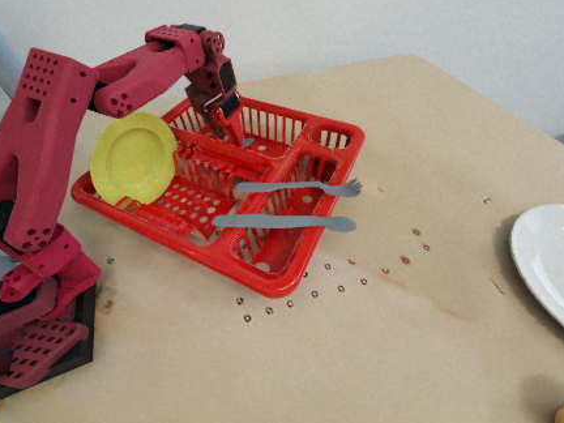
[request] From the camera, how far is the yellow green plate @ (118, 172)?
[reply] 35.1 cm.
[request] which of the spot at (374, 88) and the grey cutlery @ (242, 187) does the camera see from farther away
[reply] The spot at (374, 88).
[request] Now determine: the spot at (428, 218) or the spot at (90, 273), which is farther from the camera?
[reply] The spot at (428, 218).
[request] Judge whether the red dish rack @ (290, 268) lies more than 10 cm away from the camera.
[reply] Yes.
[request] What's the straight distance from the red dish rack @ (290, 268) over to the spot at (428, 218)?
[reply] 22.3 cm.
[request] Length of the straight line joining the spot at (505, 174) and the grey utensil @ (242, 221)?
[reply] 41.0 cm.
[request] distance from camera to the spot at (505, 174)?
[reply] 42.2 cm.
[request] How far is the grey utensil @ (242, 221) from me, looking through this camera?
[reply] 29.5 cm.
